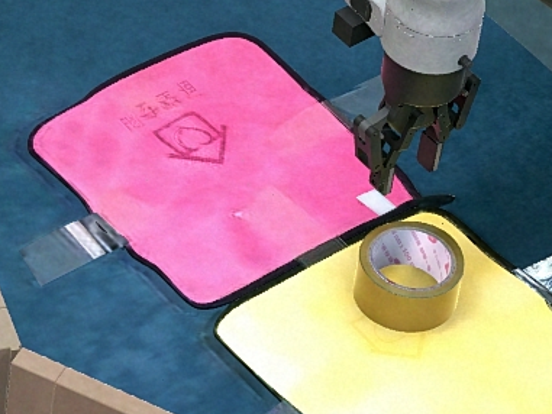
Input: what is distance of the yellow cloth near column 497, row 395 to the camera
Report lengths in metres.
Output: Approximately 3.51 m.
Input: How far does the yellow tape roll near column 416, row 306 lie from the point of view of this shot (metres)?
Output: The yellow tape roll near column 416, row 306 sits about 3.53 m away.
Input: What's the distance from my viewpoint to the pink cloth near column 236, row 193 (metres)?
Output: 3.66 m.
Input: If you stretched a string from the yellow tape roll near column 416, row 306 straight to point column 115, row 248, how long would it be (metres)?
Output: It's about 0.30 m.
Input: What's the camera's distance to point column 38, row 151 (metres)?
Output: Roughly 3.67 m from the viewpoint.
